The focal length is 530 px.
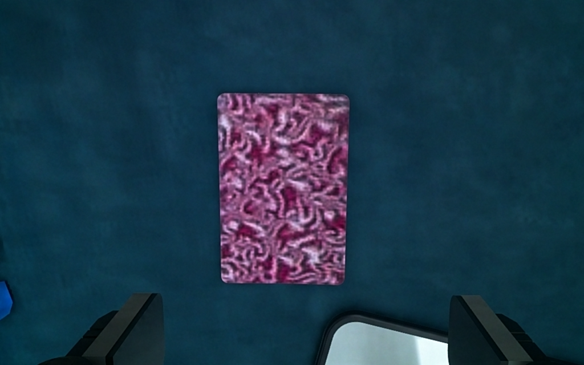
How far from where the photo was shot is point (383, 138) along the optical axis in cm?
23.4

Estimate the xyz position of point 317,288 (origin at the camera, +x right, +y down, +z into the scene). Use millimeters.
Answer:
(12, 50, 250)

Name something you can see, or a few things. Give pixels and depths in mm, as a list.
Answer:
- playing card (286, 183): 239 mm

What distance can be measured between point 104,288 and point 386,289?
0.134 meters

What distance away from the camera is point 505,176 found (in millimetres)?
236

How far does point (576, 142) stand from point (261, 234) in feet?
0.476

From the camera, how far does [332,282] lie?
24.6 centimetres

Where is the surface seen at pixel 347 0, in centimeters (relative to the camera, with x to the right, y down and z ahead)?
(2.3, -7.7, 22.3)

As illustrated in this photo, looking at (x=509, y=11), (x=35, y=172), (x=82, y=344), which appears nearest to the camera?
(x=82, y=344)

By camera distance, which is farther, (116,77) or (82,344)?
(116,77)

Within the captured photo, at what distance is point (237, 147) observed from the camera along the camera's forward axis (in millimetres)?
235

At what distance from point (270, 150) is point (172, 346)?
0.355 ft

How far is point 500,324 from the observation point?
12.3 centimetres

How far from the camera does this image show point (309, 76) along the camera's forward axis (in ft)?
0.754

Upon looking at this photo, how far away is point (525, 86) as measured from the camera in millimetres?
228

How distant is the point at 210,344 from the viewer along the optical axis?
258 millimetres

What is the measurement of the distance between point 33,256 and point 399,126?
18.0 centimetres

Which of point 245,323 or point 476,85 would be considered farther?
point 245,323
